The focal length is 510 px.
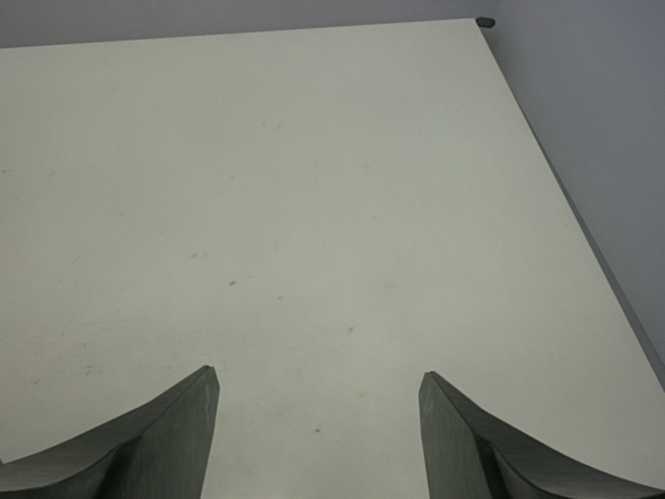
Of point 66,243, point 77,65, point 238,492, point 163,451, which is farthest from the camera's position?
point 77,65

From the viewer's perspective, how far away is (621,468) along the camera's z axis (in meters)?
0.348

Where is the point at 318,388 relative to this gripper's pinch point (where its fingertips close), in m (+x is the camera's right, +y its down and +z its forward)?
(-0.006, 0.072, 0.237)

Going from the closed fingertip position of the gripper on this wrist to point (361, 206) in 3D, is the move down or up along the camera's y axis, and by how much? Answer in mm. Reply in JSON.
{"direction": "up", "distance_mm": 72}

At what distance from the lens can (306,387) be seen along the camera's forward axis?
14.89 inches

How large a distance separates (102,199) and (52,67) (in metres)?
0.231

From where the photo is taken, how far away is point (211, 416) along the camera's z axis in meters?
0.140

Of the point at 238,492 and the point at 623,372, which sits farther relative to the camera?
the point at 623,372

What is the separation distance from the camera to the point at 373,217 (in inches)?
18.63

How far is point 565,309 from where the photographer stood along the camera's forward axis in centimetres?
41.9

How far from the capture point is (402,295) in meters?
0.425

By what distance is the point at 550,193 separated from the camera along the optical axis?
0.494 metres

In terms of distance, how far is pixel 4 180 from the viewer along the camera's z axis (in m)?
0.495

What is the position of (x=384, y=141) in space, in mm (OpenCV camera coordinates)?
(54, -112, 533)

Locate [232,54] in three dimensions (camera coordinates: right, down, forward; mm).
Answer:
(-122, -237, 619)

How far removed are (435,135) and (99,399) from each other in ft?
1.309

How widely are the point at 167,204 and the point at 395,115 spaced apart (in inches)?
10.25

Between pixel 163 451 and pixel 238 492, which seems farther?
pixel 238 492

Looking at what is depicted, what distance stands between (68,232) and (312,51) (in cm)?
35.3

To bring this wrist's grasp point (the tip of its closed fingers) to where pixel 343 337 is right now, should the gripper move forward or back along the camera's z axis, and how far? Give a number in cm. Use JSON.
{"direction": "forward", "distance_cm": 26.1}

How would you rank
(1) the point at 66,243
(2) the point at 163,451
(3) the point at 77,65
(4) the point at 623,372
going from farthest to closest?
(3) the point at 77,65
(1) the point at 66,243
(4) the point at 623,372
(2) the point at 163,451

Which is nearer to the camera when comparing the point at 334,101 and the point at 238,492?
the point at 238,492

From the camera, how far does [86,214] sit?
0.472 m

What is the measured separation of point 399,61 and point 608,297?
360mm

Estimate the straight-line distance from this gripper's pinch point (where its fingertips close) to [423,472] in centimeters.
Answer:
24.5

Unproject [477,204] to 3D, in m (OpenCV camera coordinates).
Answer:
(0.138, -0.043, 0.484)

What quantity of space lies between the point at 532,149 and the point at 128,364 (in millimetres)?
434
